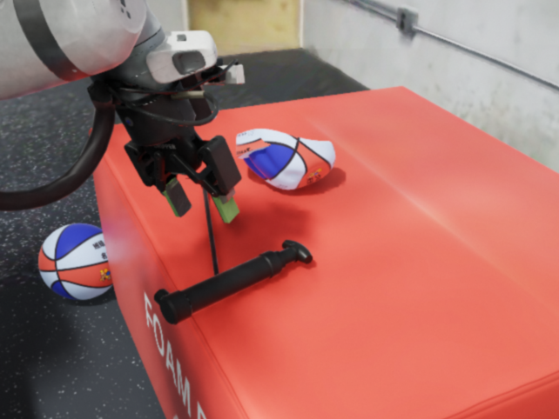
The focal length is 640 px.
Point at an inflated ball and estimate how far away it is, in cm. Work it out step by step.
Position in the image: (72, 269)
Opposite edges: (65, 225), (80, 299)
Apparent size = sqrt((80 - 65)^2 + (299 - 225)^2) = 76 px
Physical size: about 16.9 cm
Distance from the camera = focal length * physical size / apparent size = 640 * 16.9 / 76 = 142.3 cm
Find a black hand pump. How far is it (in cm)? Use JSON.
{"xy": [210, 294], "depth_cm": 76.8}
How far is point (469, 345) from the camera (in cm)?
75.5
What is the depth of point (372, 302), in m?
0.815
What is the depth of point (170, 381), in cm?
100.4
